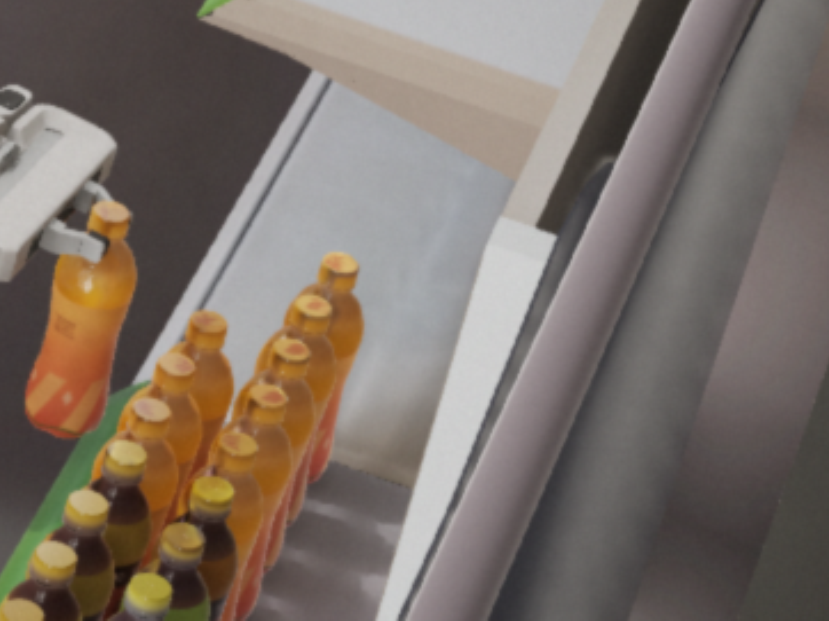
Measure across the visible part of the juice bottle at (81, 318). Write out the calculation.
Physical size ≈ 5.7 cm
Edge pixels: (50, 311), (120, 328)
Size in the image = √((120 − 50)² + (328 − 311)²) = 72 px
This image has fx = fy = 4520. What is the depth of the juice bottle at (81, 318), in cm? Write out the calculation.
Depth = focal length × physical size / size in the image = 4520 × 5.7 / 72 = 357.8 cm
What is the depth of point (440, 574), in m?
1.94
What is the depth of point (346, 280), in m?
3.58
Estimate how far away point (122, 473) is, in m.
3.31
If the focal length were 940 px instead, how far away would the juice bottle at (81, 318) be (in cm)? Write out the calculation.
Depth = focal length × physical size / size in the image = 940 × 5.7 / 72 = 74.4 cm
